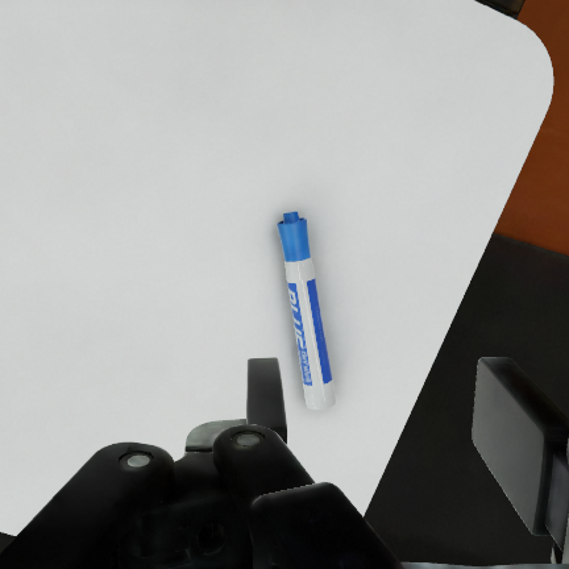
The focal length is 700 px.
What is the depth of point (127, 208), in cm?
41.7
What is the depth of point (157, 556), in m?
0.117
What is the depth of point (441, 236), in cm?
42.6
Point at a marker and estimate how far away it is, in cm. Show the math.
Position in the image: (320, 379)
Edge pixels: (297, 261), (322, 409)
Span in pixels = √((322 − 297)² + (409 − 261)²) = 150 px
Actual span ≈ 9.2 cm
Depth = focal length × actual span ÷ span in pixels = 700 × 9.2 ÷ 150 = 42.9 cm
